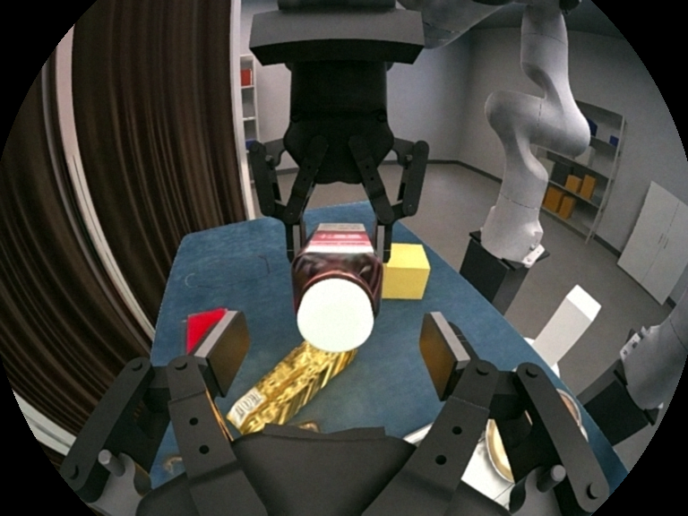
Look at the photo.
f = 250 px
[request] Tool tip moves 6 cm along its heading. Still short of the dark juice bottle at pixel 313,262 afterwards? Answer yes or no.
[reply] no
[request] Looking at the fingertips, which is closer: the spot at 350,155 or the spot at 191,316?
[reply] Of the spot at 350,155 and the spot at 191,316, the fingers are closer to the spot at 350,155.
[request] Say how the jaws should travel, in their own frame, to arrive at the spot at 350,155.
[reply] In the end effector's own frame, reaching the spot at 350,155 takes a move of 1.0 cm to the right, 8.5 cm up and 8.1 cm forward.
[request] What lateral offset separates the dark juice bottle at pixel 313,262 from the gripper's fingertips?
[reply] The left-right offset of the dark juice bottle at pixel 313,262 with respect to the end effector is 1.2 cm to the left.
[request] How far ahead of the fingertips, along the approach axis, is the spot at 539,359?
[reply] The approach depth from the fingertips to the spot at 539,359 is about 11.9 cm.
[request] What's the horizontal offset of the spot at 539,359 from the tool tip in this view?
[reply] Measured sideways from the fingers, the position of the spot at 539,359 is 32.2 cm to the right.
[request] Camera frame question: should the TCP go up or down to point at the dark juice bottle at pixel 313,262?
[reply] For the jaws to point directly at the dark juice bottle at pixel 313,262, the camera frame direction is up.
